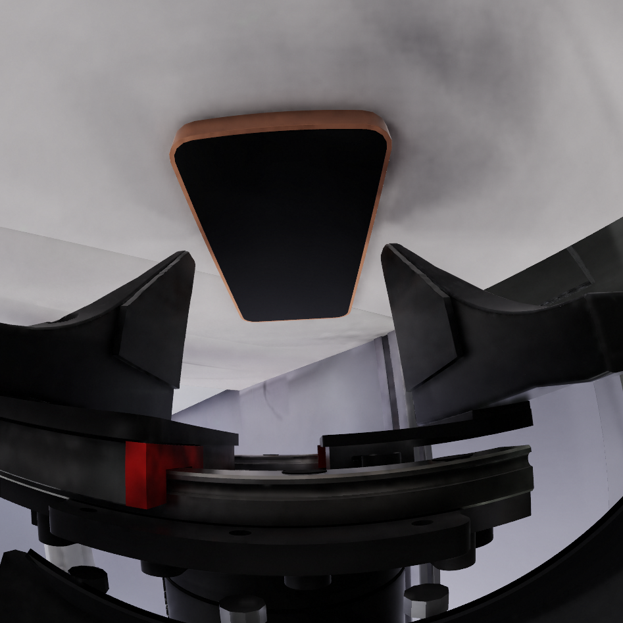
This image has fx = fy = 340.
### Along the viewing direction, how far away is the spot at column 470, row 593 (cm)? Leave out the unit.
83.7

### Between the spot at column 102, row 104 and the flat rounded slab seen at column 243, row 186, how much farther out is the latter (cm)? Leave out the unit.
3.5

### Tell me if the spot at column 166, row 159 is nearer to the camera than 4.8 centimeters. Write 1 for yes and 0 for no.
0

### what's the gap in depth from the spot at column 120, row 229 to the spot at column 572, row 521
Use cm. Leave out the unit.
51.7

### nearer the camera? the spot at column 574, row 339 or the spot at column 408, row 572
spot at column 574, row 339

